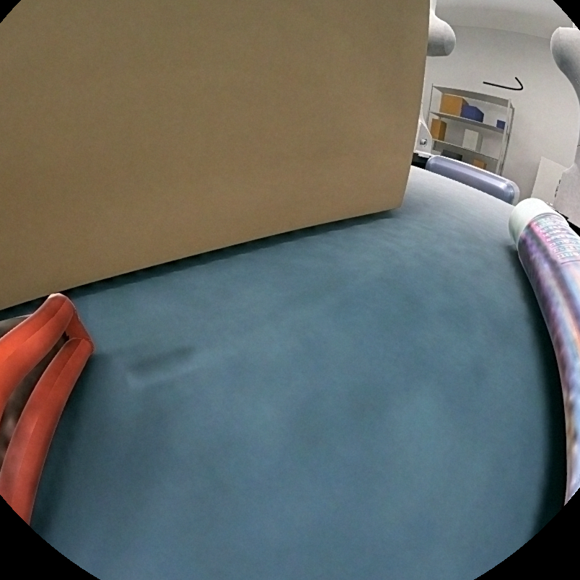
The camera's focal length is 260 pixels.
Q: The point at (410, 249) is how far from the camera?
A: 0.093 metres
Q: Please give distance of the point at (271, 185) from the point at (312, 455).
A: 0.068 metres
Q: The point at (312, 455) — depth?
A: 0.034 metres
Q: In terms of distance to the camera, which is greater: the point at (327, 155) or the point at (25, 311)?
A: the point at (327, 155)
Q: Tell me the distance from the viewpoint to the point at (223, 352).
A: 0.048 metres
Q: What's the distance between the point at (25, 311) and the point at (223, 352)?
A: 0.060 metres
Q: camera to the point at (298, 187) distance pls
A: 0.077 metres
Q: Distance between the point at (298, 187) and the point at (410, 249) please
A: 0.051 metres
